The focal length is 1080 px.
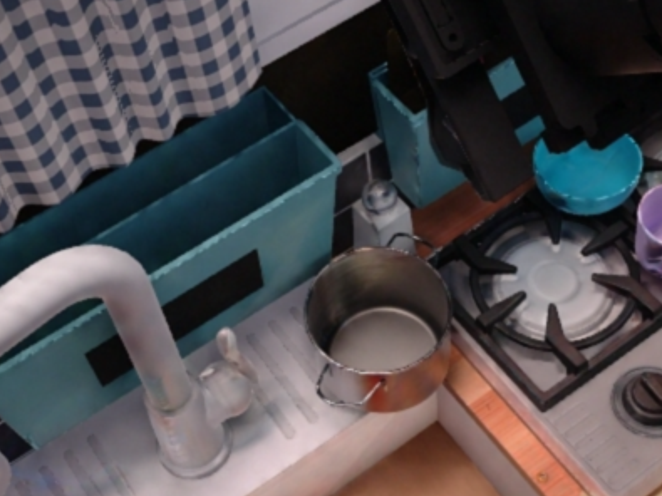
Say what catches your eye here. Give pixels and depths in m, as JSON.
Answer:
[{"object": "tap lever", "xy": [222, 381], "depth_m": 0.675}, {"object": "knob", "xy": [652, 396], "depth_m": 0.673}, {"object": "silver metal pot", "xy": [372, 335], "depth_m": 0.745}]

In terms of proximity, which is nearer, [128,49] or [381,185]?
[128,49]

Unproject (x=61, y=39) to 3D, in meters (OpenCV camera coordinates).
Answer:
(-0.125, -0.097, 0.497)

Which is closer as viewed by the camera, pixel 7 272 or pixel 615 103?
pixel 615 103

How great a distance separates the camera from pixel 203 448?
2.242 ft

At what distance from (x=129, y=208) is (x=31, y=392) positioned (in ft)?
0.428

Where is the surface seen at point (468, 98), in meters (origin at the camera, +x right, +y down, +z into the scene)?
(0.050, -0.054, 0.391)

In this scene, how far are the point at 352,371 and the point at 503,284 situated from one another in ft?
0.467

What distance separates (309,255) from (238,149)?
0.269 feet

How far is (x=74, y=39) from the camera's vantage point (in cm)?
49.7

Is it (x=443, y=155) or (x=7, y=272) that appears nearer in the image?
(x=443, y=155)

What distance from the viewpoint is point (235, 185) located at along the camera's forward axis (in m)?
0.655

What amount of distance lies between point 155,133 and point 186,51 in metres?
0.051

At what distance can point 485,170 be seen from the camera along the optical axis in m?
0.397

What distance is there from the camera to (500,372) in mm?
710

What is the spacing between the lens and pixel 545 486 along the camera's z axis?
677 mm

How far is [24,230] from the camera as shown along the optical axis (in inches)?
24.76

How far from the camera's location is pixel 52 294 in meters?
0.509
